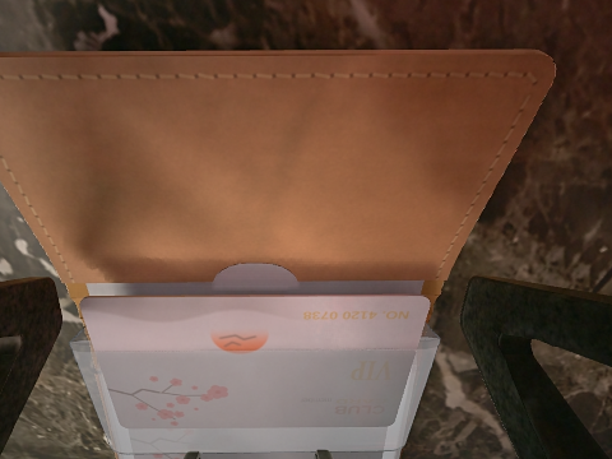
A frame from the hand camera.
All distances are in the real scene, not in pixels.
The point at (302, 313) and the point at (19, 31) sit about 91 mm from each other.
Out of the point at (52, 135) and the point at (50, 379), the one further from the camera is the point at (50, 379).
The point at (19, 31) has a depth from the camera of 76 mm.
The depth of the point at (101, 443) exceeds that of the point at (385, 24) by 46 mm.
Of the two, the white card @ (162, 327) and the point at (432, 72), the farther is the white card @ (162, 327).
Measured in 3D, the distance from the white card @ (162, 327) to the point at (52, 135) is 51 mm.
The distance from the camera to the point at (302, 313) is 92 mm.
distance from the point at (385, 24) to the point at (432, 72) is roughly 28 mm
